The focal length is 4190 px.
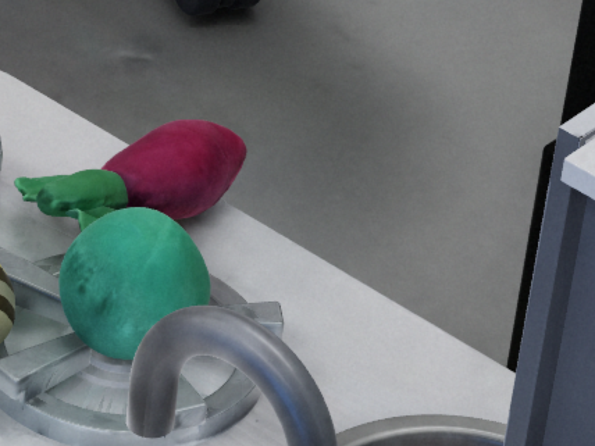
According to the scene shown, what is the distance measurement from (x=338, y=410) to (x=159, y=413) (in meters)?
0.192

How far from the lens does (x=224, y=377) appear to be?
6.125 ft

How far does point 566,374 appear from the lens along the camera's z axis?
1.450 meters

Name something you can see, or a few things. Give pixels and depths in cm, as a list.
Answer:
- magenta beet toy (171, 186): 191.6 cm
- green round toy (149, 256): 181.4 cm
- tap spout (189, 339): 164.6 cm

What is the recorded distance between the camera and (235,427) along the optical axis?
6.050 ft

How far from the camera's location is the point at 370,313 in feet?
6.297

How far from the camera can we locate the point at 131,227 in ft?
5.970

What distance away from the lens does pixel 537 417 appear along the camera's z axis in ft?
4.785

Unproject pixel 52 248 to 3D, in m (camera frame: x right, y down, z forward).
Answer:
(-0.113, 0.012, 1.933)

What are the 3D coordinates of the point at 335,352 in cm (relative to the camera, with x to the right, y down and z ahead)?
(1.7, 5.8, 189.4)

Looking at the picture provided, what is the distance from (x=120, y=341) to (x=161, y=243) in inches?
1.82

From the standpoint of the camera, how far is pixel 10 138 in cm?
199.7

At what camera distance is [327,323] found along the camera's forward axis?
191.0 cm
